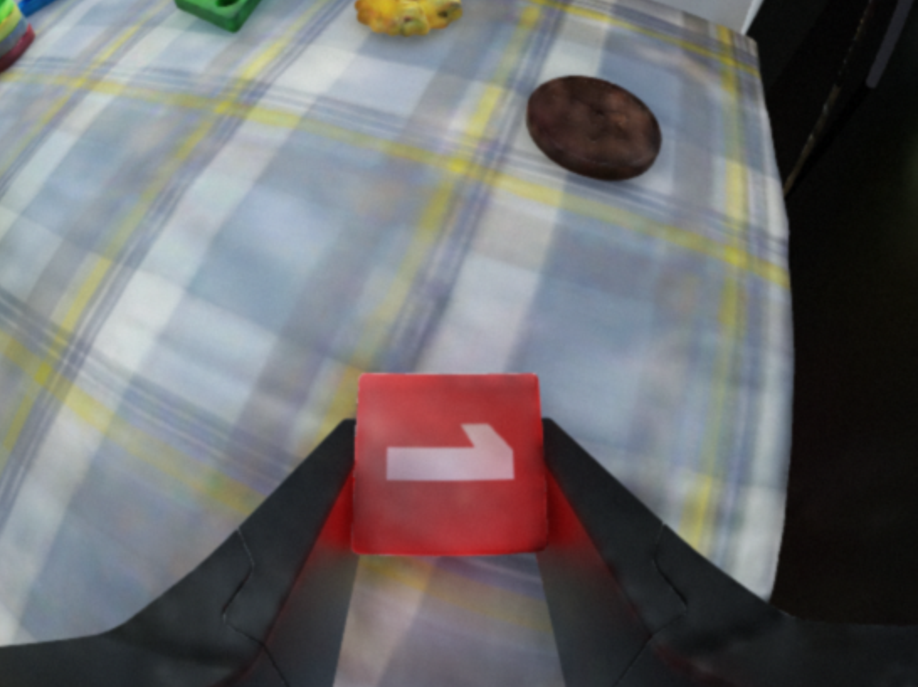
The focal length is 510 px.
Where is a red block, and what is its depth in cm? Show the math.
Location: (441, 440)
Opposite edges: (354, 464), (542, 464)
Apparent size = 542 - 354 = 188 px
Actual size ~ 2.9 cm
Distance = focal length * actual size / apparent size = 510 * 2.9 / 188 = 7.9 cm
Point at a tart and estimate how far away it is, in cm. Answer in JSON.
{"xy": [424, 9], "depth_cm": 18.2}
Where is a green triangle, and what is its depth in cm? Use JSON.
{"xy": [221, 5], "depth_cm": 19.5}
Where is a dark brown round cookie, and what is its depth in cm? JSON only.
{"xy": [606, 138], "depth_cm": 14.9}
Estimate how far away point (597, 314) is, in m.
0.126
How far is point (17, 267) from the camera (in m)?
0.131
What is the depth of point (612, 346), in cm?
12.2
